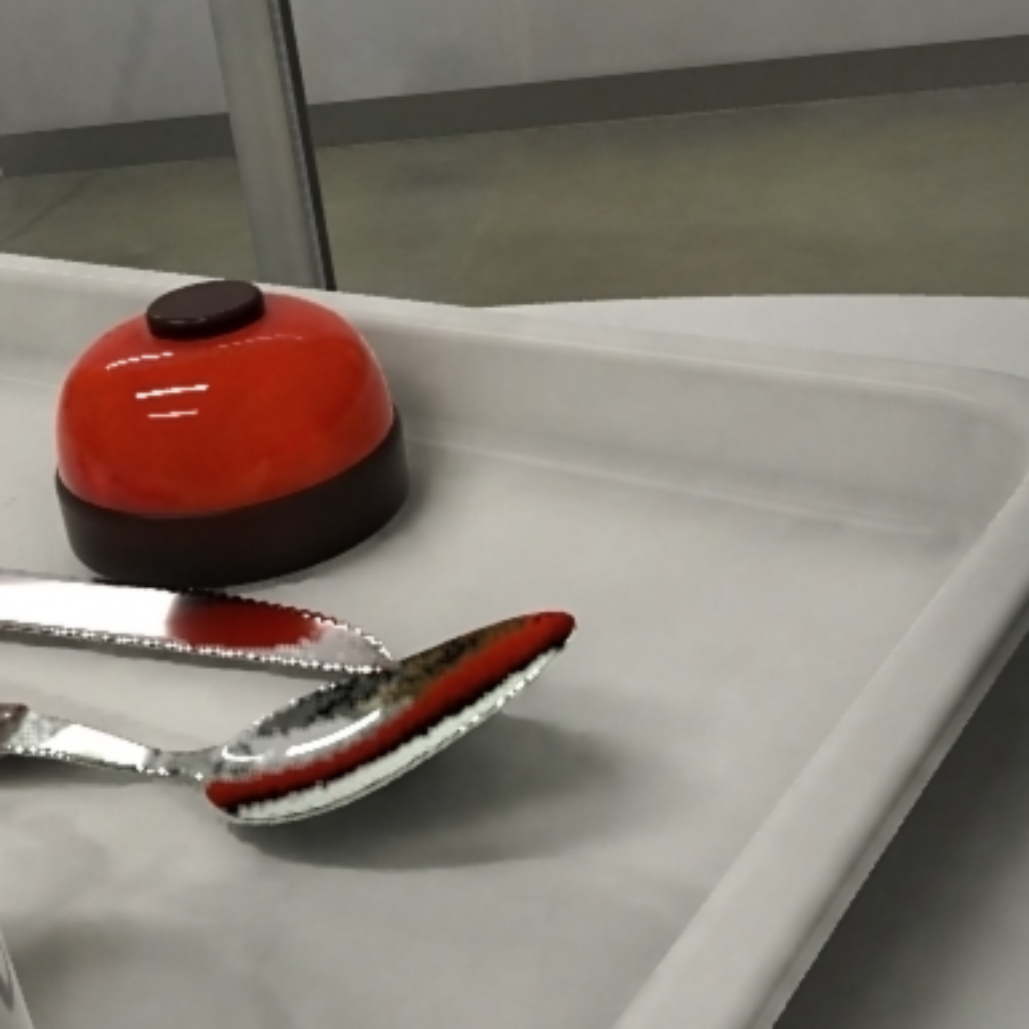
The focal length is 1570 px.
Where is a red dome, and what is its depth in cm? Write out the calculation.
Pixel: (255, 386)
Opposite edges: (56, 466), (392, 399)
Apparent size = √((392 − 56)² + (466 − 399)²) = 343 px
True size ≈ 6.5 cm
Depth = focal length × true size ÷ apparent size = 1570 × 6.5 ÷ 343 = 29.8 cm
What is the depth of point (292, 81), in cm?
183.1
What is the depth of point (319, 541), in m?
0.290
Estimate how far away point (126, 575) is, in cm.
29.3
